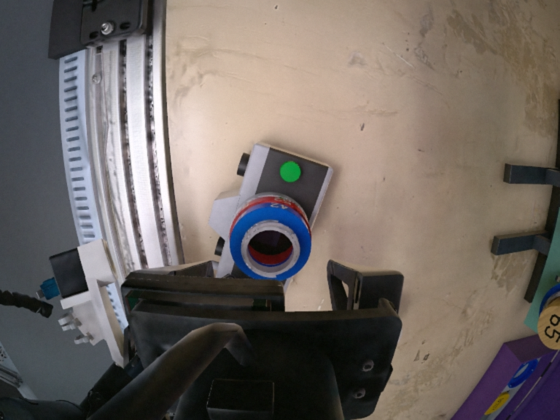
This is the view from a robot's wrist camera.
Q: hey which is further back, the spot at 239,97 or the step ring near 249,224
A: Between the spot at 239,97 and the step ring near 249,224, the greater distance from the camera belongs to the spot at 239,97.
Q: Using depth, how far is the step ring near 249,224 from the red ring near 259,200? Report lengths in cm. Round it.
A: A straight line from the step ring near 249,224 to the red ring near 259,200 would be 2 cm long.
Q: At what distance from the camera does the red ring near 259,200 appear? Report lengths in cm. Round it.
A: Along the camera's viewing axis, the red ring near 259,200 is 21 cm out.
Q: How far off is the spot at 79,89 from whoever took this picture? Report lengths in cm. Round it.
A: The z-distance from the camera to the spot at 79,89 is 23 cm.
Q: Between the spot at 100,266 and the spot at 360,385, how far is it? Report lengths in cm. Round it.
A: The estimated distance from the spot at 100,266 to the spot at 360,385 is 17 cm.
